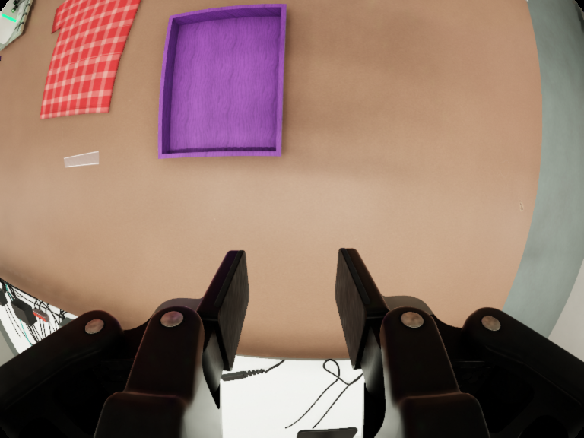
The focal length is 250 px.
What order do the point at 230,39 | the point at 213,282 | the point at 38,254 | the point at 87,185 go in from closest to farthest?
the point at 213,282 < the point at 230,39 < the point at 87,185 < the point at 38,254

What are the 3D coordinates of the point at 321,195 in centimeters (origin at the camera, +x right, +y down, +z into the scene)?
(5.3, -4.4, 44.7)

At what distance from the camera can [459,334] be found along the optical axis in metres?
0.042

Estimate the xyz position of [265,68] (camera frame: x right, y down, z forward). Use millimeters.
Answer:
(-48, -267, 379)

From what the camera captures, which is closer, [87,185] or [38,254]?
[87,185]

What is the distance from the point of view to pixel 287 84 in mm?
392

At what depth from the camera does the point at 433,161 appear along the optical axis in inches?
16.96

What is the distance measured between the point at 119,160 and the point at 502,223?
0.908 m

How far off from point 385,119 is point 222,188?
330 millimetres

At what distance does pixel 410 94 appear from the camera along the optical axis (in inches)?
15.58

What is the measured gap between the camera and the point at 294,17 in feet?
1.163

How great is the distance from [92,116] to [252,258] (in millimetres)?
484

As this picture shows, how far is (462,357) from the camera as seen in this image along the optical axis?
3.6 centimetres

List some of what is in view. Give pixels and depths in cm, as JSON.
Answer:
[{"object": "box", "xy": [235, 90], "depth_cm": 38.9}]

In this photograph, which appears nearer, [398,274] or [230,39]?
[230,39]

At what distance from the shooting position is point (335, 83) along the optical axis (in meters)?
0.392

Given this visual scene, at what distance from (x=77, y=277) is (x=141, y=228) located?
31.9 centimetres

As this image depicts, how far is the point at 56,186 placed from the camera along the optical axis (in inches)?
16.75
